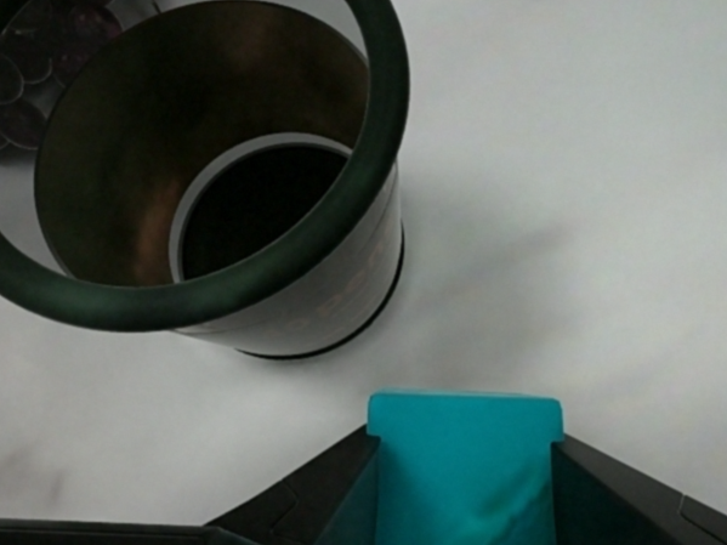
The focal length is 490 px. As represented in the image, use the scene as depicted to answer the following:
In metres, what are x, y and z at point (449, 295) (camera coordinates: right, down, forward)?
(0.032, 0.009, 0.177)

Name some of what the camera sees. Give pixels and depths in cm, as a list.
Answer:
- teal cube [456,527]: 8.8 cm

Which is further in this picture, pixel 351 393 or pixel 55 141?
pixel 351 393

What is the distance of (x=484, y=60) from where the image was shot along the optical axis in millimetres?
201

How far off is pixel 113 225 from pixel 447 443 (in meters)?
0.112

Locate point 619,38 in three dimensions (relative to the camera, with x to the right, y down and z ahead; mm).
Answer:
(106, -96, 198)

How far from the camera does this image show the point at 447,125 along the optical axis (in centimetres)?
19.5

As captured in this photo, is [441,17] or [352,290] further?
[441,17]

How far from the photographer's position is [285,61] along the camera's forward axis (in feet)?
0.480

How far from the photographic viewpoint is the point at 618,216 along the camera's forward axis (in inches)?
7.01

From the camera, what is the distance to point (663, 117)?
186 mm

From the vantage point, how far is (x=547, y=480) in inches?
3.49

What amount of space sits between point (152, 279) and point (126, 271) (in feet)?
0.046

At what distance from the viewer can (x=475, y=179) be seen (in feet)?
0.618

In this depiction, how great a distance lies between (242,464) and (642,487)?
135 mm

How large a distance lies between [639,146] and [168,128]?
0.554 feet

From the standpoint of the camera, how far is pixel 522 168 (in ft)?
0.614

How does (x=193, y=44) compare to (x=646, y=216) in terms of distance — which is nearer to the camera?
(x=193, y=44)
